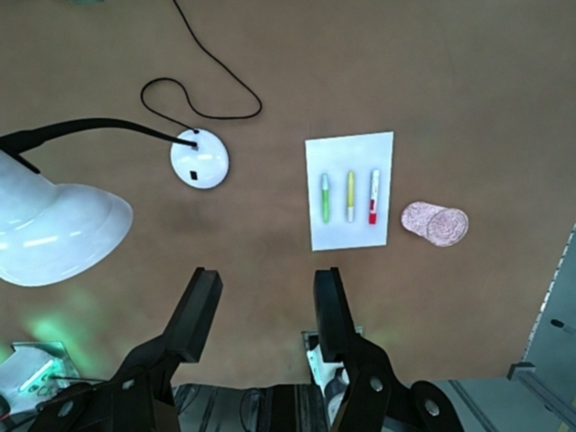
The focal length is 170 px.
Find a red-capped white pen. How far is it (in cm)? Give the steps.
Location: (373, 195)
Opposite edges: (373, 213), (376, 170)
Span in pixels = sqrt((376 - 373)^2 + (213 - 170)^2) = 43 px
True span: about 10.9 cm
Distance = focal length * true span / span in pixels = 170 * 10.9 / 43 = 43.1 cm
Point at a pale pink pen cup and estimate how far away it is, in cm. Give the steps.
Location: (416, 216)
Opposite edges: (430, 241), (437, 206)
Span in pixels = sqrt((437 - 430)^2 + (241 - 206)^2) = 36 px
True span: about 8.2 cm
Distance = focal length * true span / span in pixels = 170 * 8.2 / 36 = 38.7 cm
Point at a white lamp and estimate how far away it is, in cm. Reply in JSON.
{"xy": [57, 246], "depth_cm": 15.1}
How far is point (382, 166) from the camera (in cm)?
43.7
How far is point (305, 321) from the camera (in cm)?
56.8
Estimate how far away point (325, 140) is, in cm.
42.1
